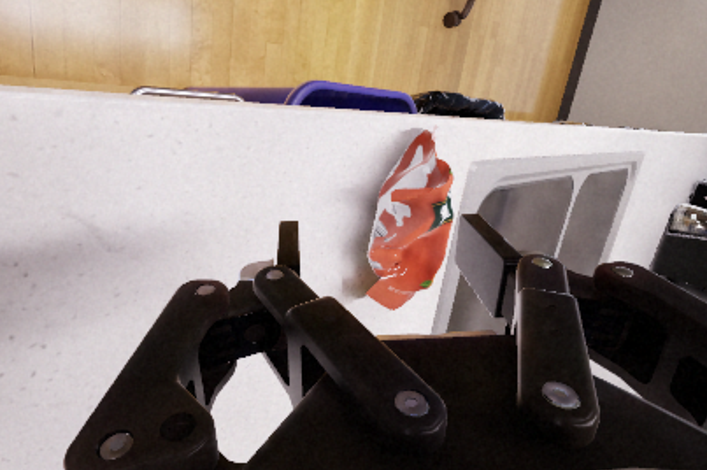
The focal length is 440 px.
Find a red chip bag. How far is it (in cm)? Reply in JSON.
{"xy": [425, 202], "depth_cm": 30.3}
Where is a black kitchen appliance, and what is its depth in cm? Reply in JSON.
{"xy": [695, 260], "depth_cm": 161.0}
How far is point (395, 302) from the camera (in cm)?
35.5
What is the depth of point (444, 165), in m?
0.309
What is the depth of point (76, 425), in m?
0.242
